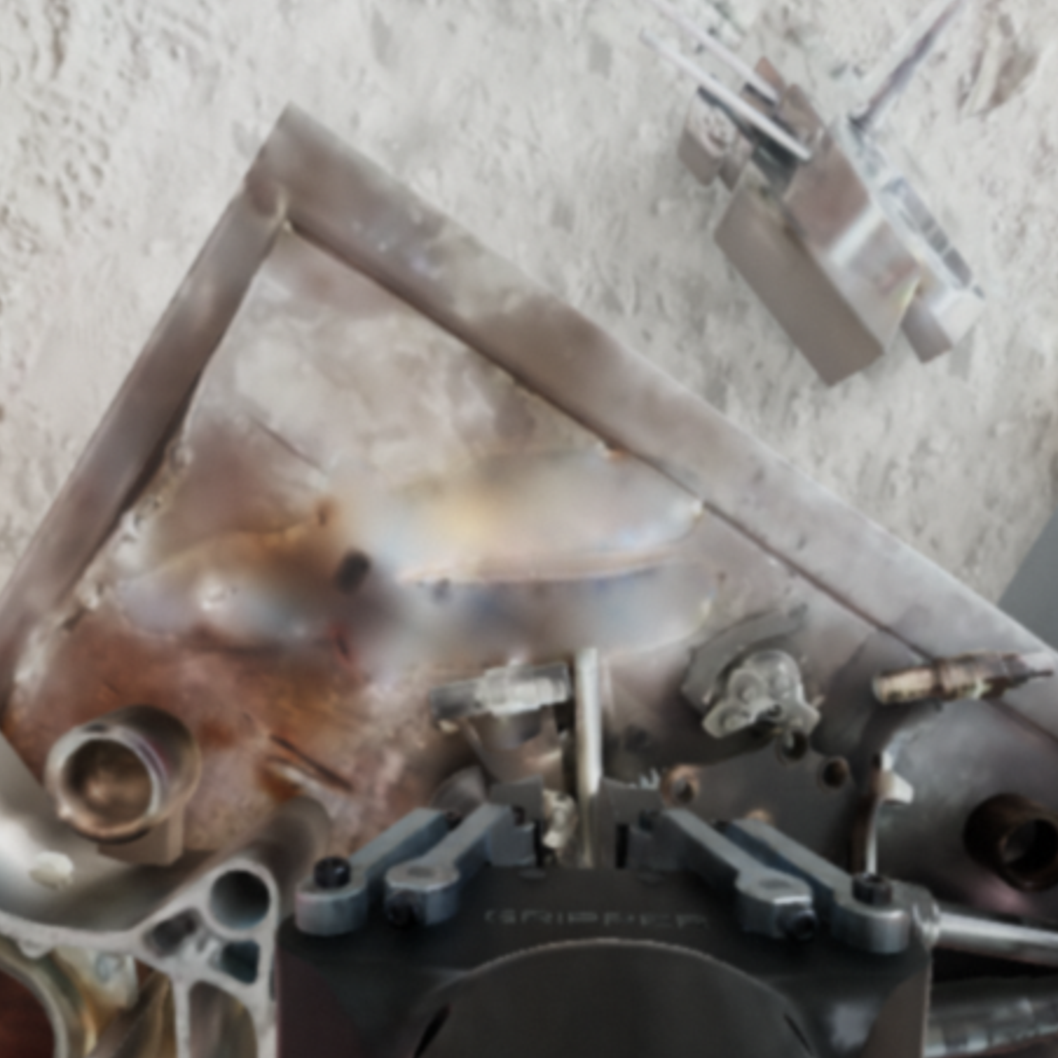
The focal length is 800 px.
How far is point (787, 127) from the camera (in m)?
0.56
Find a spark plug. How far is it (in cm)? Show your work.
Pixel: (970, 677)
Edge pixels: (873, 681), (1055, 669)
Apparent span = √((1055 − 873)² + (681 − 669)²) = 182 px
True span ≈ 5.9 cm
Distance from the camera = focal length × true span ÷ apparent span = 800 × 5.9 ÷ 182 = 25.9 cm
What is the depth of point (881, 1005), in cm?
10.1
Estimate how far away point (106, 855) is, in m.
0.27
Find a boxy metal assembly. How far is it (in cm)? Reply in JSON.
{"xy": [799, 176], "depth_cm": 56.8}
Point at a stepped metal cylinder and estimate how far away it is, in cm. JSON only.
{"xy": [984, 1014], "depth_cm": 27.4}
